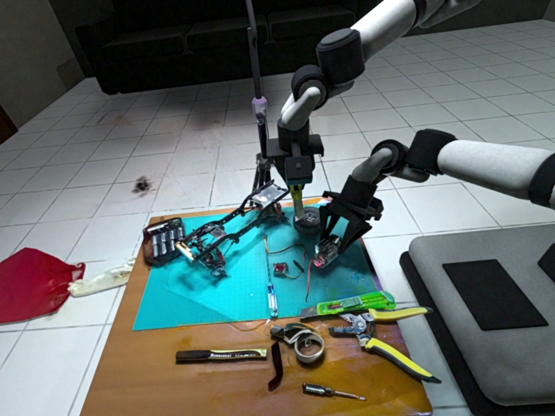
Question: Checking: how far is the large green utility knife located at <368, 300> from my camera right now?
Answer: 0.521 meters

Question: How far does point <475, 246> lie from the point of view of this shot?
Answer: 0.898 meters

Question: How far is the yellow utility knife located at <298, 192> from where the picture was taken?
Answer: 0.597 meters

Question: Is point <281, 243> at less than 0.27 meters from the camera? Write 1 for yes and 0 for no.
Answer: 0

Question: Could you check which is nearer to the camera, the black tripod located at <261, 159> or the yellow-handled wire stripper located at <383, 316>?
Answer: The yellow-handled wire stripper

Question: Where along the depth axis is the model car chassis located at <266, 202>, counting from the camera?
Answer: 0.667 meters

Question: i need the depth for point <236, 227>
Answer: 0.699 meters

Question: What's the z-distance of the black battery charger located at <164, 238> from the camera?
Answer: 0.648 meters

